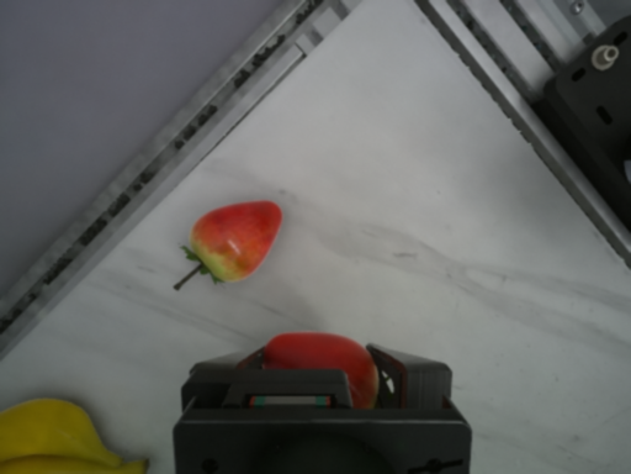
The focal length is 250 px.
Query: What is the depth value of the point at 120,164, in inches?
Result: Roughly 10.1 inches.
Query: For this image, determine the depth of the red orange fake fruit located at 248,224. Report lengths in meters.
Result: It's roughly 0.170 meters from the lens.
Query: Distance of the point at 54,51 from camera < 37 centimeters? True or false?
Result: True.
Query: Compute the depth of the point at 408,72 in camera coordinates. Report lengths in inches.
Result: 8.0 inches from the camera.
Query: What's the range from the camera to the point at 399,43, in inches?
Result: Estimated at 7.9 inches.
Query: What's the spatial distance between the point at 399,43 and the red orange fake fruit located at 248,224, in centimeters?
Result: I get 18.6 centimeters.
